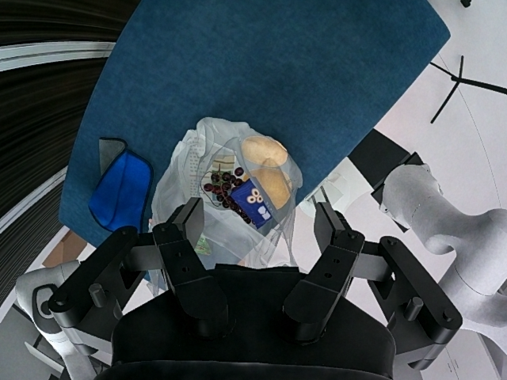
Sideways, where's pixel [474, 321] compared to the fingertips?
Answer:
Right: 359 mm
Sideways, where's pixel [492, 286] compared to the fingertips?
Answer:
Right: 379 mm
Sideways, where's pixel [450, 228] compared to the fingertips?
Answer:
Right: 350 mm
vertical offset of pixel [450, 228] from the tool axis in the tool frame?
Answer:
Down: 120 mm
what is distance of pixel [492, 286] to the camera
Answer:
240 mm
